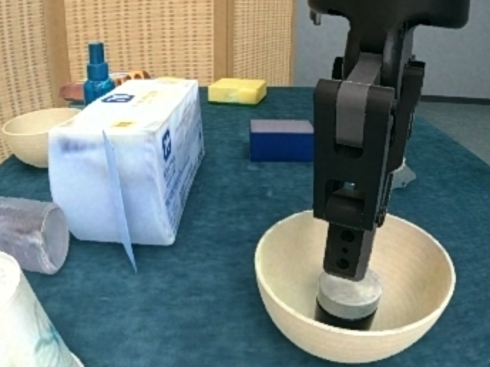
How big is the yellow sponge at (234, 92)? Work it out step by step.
Physical span: about 12.1 cm
Endpoints: (207, 92), (266, 92)
Span in the image = 266 - 207 = 59 px
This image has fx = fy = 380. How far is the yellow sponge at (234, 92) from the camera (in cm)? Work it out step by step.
Distance = focal length * physical span / span in the image = 380 * 12.1 / 59 = 77.9 cm
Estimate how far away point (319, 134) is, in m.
0.122
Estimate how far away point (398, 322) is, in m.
0.214
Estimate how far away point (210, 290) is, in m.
0.259
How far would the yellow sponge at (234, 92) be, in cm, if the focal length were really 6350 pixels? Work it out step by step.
Distance = focal length * physical span / span in the image = 6350 * 12.1 / 59 = 1302.3 cm
